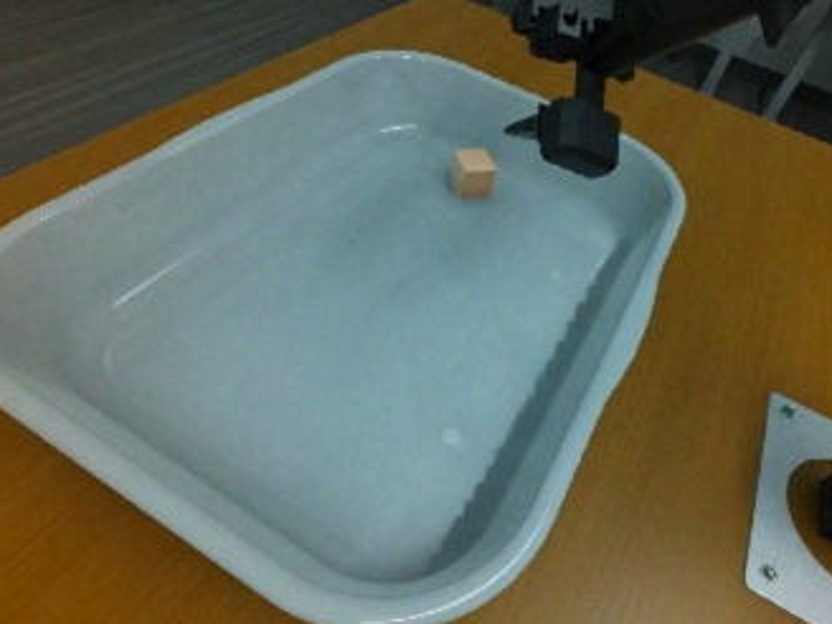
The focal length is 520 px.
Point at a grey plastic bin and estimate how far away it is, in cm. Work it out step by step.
Pixel: (221, 351)
Edge pixels: (81, 186), (588, 439)
Size in the image = sqrt((588 - 81)^2 + (439 - 186)^2) = 567 px
Actual size ≈ 47.0 cm
Distance = focal length * actual size / size in the image = 520 * 47.0 / 567 = 43.1 cm
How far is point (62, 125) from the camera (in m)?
1.756
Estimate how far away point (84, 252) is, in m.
0.451
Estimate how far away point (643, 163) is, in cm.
65.3
